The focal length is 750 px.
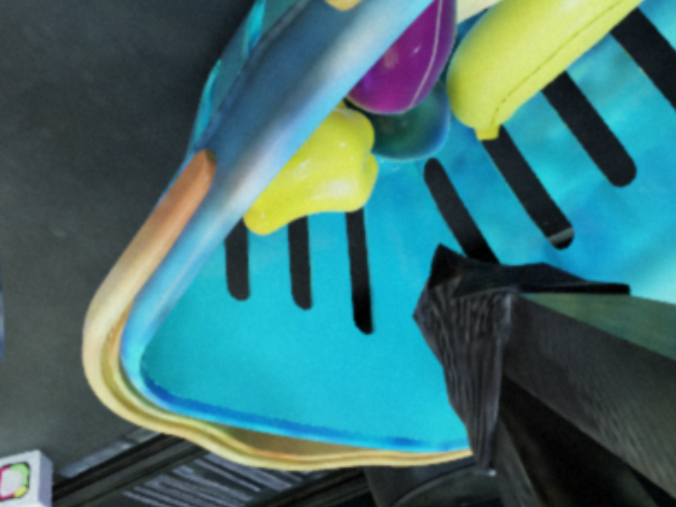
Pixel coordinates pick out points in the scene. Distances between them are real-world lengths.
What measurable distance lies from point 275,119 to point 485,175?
0.608 feet

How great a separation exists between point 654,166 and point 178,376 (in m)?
0.181

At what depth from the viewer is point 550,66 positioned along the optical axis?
275 mm

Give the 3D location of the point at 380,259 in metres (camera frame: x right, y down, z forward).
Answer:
(0.018, 0.002, 0.329)

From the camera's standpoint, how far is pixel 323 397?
10.94 inches

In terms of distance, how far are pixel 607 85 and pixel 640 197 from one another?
1.76 inches

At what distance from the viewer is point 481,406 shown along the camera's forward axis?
0.286 ft

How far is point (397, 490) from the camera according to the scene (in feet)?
1.362

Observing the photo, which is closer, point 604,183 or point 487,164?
point 604,183

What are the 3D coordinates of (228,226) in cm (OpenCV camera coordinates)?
(-2.5, -0.6, 17.1)

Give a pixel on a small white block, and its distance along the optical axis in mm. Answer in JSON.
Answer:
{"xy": [12, 490], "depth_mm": 490}

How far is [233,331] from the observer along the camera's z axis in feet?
0.858

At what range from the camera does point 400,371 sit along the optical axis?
0.308 metres

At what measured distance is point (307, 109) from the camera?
0.149 metres

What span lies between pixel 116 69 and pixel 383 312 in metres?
0.146

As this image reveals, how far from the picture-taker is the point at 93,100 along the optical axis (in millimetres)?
290

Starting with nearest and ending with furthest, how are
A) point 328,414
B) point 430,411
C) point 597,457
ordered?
point 597,457 < point 328,414 < point 430,411

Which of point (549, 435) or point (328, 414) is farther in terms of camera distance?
point (328, 414)
